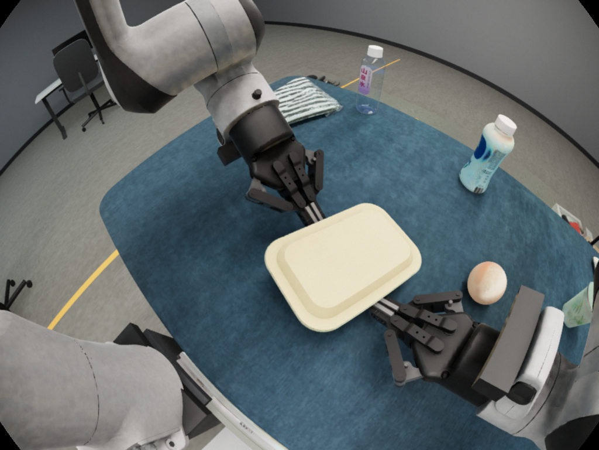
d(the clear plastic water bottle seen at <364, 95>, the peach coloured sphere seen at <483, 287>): 0.479 metres
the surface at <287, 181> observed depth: 0.303 metres
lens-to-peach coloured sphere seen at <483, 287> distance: 0.265 metres
